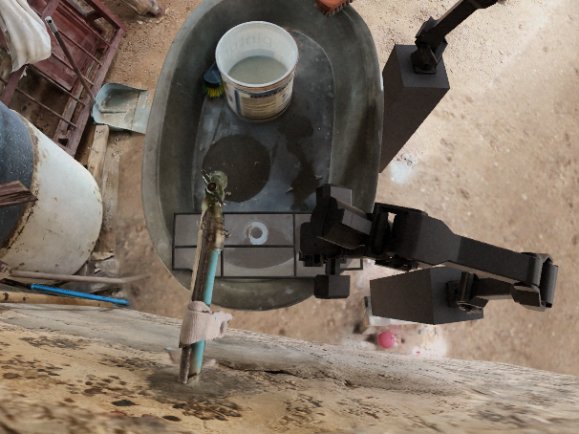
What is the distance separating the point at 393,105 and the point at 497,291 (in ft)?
2.20

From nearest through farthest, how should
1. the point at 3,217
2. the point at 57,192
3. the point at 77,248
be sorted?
the point at 3,217 < the point at 57,192 < the point at 77,248

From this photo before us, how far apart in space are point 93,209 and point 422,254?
1.43 metres

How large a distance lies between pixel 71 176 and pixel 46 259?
321 mm

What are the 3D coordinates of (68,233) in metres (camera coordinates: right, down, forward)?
(-0.816, 0.055, 1.383)

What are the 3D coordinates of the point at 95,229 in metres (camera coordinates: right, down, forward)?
(-0.805, 0.047, 1.589)

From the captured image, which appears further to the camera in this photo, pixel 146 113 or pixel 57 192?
pixel 146 113

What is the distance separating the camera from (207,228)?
0.48m

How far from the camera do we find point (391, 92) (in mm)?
1165

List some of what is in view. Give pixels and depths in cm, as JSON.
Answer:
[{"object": "white cloth", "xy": [16, 19], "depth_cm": 123.2}]

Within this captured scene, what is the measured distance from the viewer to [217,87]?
996 millimetres

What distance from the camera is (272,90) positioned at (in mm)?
859

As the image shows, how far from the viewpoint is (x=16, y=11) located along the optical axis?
1.22 meters

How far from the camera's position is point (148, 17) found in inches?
80.17

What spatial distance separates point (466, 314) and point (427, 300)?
0.350 ft

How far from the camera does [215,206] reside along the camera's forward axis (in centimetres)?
48.8

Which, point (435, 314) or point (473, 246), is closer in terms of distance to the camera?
point (473, 246)

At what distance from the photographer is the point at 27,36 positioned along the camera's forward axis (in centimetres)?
132.5
